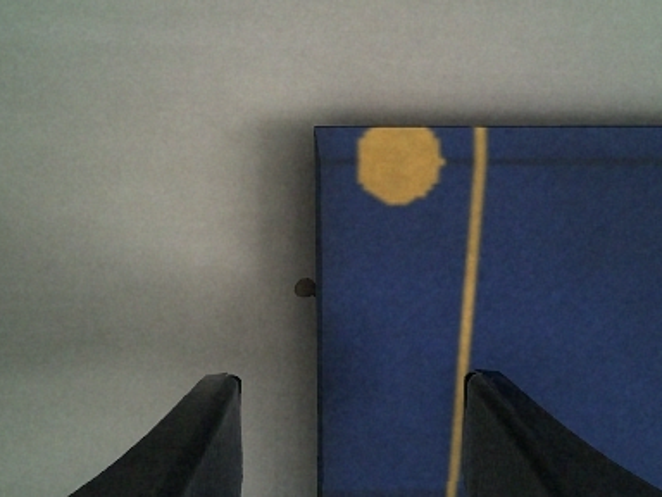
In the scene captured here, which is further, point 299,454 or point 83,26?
point 299,454

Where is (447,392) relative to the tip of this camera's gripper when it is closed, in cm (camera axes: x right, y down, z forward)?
(2.1, 0.0, 1.7)

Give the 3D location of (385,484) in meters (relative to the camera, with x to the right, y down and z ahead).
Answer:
(0.012, 0.053, 0.146)

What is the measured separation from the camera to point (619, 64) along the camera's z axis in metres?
0.121

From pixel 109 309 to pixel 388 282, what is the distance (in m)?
0.060

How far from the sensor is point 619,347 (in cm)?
13.3

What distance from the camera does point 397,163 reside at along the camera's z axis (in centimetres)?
11.8

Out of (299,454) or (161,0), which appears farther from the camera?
(299,454)

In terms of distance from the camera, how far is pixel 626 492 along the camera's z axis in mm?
75

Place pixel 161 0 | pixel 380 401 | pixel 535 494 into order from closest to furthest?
1. pixel 535 494
2. pixel 161 0
3. pixel 380 401

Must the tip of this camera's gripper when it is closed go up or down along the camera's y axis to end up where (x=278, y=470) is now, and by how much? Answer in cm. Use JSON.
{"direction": "down", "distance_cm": 2.2}

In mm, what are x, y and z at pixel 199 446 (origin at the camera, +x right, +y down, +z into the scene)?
(-18, 27, 89)

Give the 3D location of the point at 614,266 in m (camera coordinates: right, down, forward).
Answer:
(0.056, 0.004, 0.126)

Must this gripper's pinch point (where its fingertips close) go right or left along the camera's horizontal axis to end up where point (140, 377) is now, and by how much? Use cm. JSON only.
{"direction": "left", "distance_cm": 4.7}

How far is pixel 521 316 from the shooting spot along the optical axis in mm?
130

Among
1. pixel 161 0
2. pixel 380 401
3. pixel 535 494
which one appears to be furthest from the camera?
pixel 380 401

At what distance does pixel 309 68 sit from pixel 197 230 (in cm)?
4.0

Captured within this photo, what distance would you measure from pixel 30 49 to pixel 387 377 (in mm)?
93

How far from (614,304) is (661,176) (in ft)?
0.088

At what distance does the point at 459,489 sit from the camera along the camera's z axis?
0.146 m

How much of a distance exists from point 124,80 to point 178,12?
1.6cm

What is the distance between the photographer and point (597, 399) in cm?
13.8

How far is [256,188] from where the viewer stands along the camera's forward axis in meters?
0.130

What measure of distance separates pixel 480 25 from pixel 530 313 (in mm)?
57

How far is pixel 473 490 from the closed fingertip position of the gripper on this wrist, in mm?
25

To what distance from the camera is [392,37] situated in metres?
0.119

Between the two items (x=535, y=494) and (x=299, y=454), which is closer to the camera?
(x=535, y=494)
